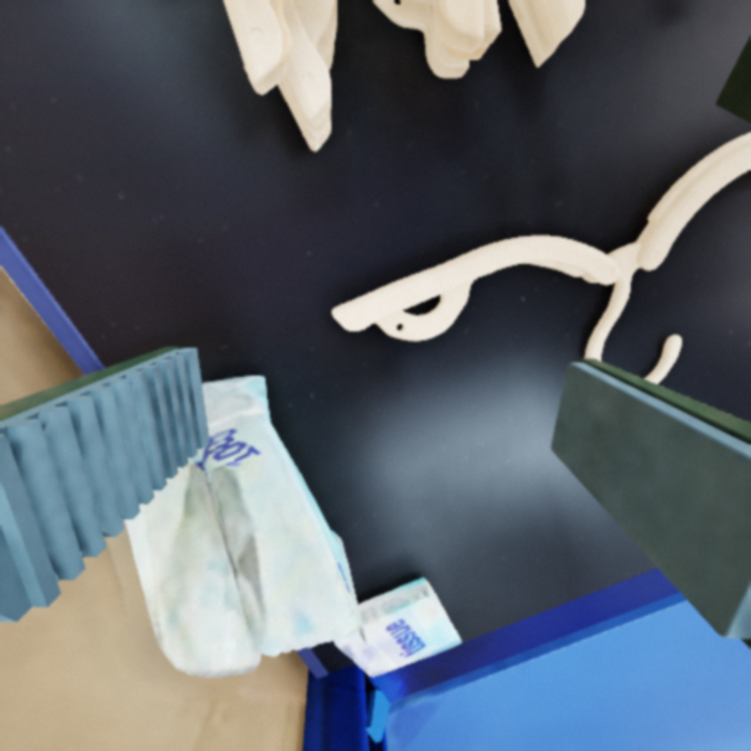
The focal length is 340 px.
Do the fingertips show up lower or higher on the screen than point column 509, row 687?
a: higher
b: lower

a

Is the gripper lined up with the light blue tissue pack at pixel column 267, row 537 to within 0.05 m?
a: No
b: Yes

a

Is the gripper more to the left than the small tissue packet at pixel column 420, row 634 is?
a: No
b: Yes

b

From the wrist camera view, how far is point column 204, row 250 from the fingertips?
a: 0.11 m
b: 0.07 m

a

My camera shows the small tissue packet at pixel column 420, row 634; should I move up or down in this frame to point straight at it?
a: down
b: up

a

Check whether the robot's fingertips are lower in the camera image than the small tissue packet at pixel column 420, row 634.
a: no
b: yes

a

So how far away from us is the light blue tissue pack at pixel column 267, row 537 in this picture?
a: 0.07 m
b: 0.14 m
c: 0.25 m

b

